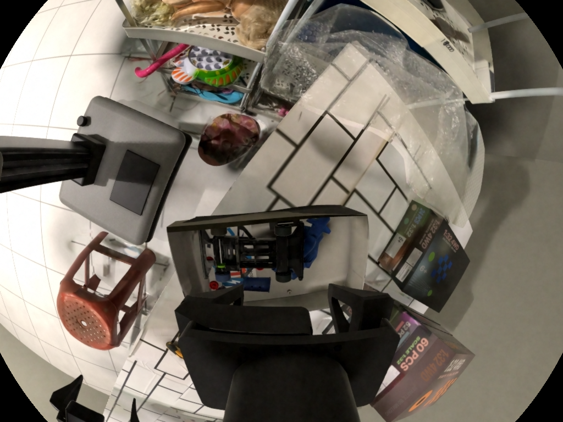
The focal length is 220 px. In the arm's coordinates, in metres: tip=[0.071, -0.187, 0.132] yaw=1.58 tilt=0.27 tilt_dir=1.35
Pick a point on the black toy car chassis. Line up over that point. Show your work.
Black toy car chassis: pixel (289, 248)
Where the gripper would land: (264, 248)
Gap right in the image ≈ 0.032 m
Gap up in the image ≈ 0.002 m
Image right, in the arm's axes = (cos(yaw), sin(yaw)) = (cos(1.58), sin(1.58)) = (-0.009, 1.000)
Image up, in the arm's axes = (-sin(yaw), cos(yaw)) = (-1.000, -0.009)
Move = gap right × image right + gap up × image up = 0.032 × (-0.009, 1.000) + 0.002 × (-1.000, -0.009) = (-0.002, 0.032) m
Target = tip + move = (0.071, -0.187) + (-0.002, 0.032) = (0.069, -0.155) m
Length of the move = √((-0.002)² + 0.032²) = 0.032 m
Lined up before the move (within 0.02 m)? 0.032 ≥ 0.02, so no
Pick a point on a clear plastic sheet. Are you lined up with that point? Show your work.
Clear plastic sheet: pixel (315, 68)
Where the gripper would land: (264, 248)
Gap right in the image ≈ 0.072 m
Gap up in the image ≈ 0.243 m
Image right, in the arm's axes = (cos(yaw), sin(yaw)) = (cos(1.58), sin(1.58)) = (-0.009, 1.000)
Image up, in the arm's axes = (-sin(yaw), cos(yaw)) = (-1.000, -0.009)
Move = gap right × image right + gap up × image up = 0.072 × (-0.009, 1.000) + 0.243 × (-1.000, -0.009) = (-0.244, 0.070) m
Target = tip + move = (0.071, -0.187) + (-0.244, 0.070) = (-0.173, -0.117) m
Length of the move = √((-0.244)² + 0.070²) = 0.254 m
Lined up (within 0.02 m)? 0.254 ≥ 0.02, so no
